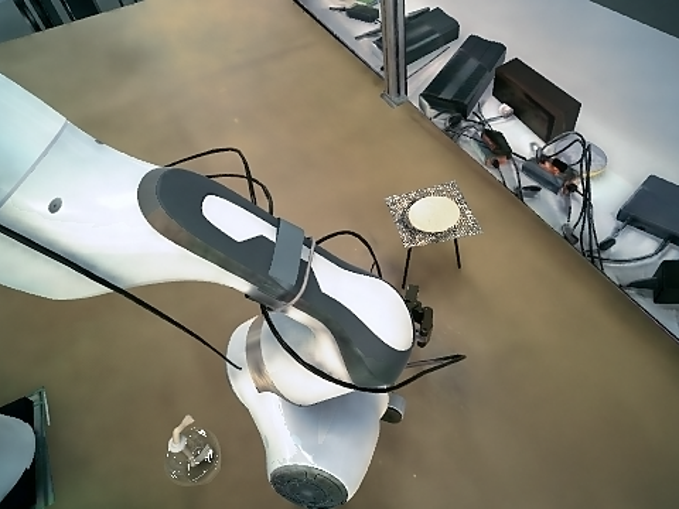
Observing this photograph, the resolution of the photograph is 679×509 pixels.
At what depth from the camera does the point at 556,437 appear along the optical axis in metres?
0.643

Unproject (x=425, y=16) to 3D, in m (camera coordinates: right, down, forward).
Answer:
(0.260, -0.724, 1.429)

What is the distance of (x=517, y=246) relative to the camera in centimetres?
86.2

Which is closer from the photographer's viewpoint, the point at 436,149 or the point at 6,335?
the point at 6,335

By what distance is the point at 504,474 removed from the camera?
0.622 meters

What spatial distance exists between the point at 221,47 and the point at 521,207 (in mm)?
1122

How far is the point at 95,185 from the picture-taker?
28.2 centimetres

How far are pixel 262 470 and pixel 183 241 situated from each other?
1.600 feet

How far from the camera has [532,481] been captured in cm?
61.2

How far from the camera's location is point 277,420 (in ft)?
1.320

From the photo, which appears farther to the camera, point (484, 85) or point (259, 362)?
point (484, 85)

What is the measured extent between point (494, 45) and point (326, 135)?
1.764ft

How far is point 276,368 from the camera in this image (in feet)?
1.299

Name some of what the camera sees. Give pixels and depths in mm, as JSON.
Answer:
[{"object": "power supply", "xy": [443, 95], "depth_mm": 1150}, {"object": "clear glass alcohol lamp", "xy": [202, 451], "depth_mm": 627}, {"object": "wire gauze", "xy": [437, 211], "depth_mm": 760}]

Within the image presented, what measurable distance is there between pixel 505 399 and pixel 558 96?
0.704 metres

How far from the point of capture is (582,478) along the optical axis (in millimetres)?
607

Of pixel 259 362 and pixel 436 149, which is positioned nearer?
pixel 259 362

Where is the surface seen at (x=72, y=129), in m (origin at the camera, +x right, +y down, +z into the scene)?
(-0.167, -0.078, 0.297)
